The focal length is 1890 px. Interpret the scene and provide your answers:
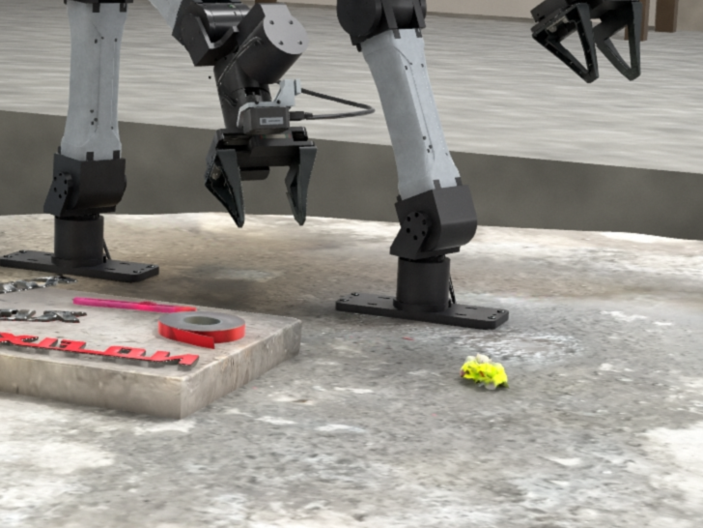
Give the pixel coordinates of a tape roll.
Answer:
(177, 328)

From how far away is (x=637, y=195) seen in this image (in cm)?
364.1

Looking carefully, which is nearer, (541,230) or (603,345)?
(603,345)

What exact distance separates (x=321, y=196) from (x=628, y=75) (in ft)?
6.084

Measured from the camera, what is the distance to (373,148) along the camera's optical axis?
381.6 centimetres

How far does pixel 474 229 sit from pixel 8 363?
62.9cm

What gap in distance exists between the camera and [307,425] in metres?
1.779

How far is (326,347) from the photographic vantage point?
207.3cm

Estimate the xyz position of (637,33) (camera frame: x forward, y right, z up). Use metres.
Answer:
(2.051, 0.311, 0.250)

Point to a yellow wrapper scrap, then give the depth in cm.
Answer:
[473,365], 194.8 cm

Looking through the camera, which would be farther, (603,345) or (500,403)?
(603,345)

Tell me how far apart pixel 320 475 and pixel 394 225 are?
1.197 metres

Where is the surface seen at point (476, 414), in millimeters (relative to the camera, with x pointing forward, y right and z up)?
(1844, 122, -147)

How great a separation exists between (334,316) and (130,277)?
0.930 ft

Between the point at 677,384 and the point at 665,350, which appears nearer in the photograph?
the point at 677,384

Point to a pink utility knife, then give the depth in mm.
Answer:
(148, 307), 2035 mm

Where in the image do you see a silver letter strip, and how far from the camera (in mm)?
(63, 316), 1973 mm

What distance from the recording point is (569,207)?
369.3cm

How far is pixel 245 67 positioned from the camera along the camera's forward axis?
205.3cm

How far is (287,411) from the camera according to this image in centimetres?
182.3

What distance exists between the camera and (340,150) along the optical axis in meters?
3.842

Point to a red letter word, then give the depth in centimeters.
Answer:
(47, 343), 185.0 centimeters
